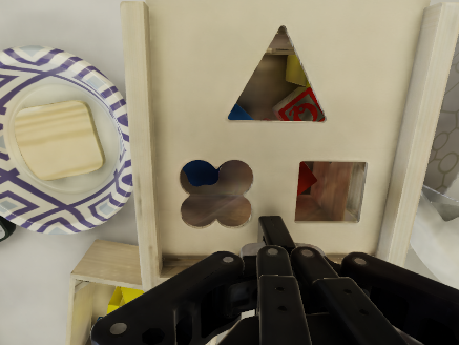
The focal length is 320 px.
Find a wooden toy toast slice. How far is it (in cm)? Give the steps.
Position in the image: (48, 139)
Edge pixels: (18, 148), (97, 132)
Size in the image = √((97 − 18)² + (148 − 132)²) = 81 px
Physical size ≈ 7.1 cm
Depth = focal length × physical size / size in the image = 320 × 7.1 / 81 = 28.0 cm
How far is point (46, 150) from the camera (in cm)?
27.8
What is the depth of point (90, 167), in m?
0.28
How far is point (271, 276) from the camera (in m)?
0.10
